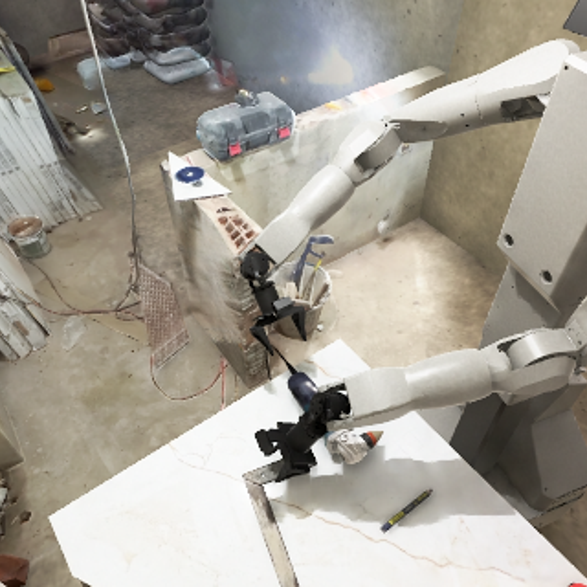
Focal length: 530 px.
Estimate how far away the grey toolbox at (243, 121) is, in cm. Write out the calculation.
Real size: about 36.7 cm
Edges: (199, 139), (287, 105)
Apparent size = sqrt((287 - 199)^2 + (139 - 105)^2) = 94 px
Depth = focal length * real size / apparent size = 530 * 36.7 / 94 = 206.9 cm
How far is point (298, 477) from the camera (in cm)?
121.8
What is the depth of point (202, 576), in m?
1.084
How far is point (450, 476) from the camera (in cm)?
120.8
